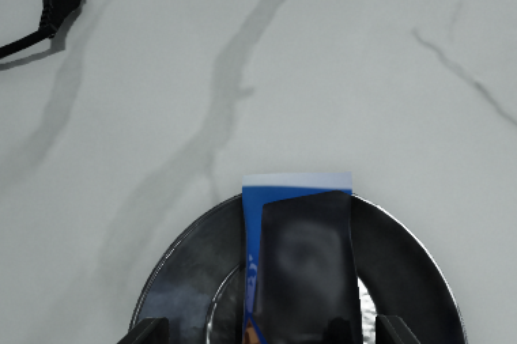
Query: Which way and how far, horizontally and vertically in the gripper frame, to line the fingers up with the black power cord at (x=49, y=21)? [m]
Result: You'd move 0.148 m to the left and 0.145 m up.
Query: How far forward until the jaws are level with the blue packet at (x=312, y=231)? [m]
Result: 0.033 m from the fingertips.
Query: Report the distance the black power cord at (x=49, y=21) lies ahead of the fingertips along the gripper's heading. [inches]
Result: 4.2 in along the approach axis.
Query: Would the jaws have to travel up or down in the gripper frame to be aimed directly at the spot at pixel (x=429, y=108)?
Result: For pointing at the spot at pixel (x=429, y=108), the required vertical shift in gripper coordinates is up.
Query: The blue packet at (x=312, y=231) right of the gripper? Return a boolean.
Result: true
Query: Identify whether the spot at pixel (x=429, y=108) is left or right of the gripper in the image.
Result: From what I can see, right.
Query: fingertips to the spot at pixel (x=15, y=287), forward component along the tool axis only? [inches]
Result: Roughly 2.4 in ahead of the tips.
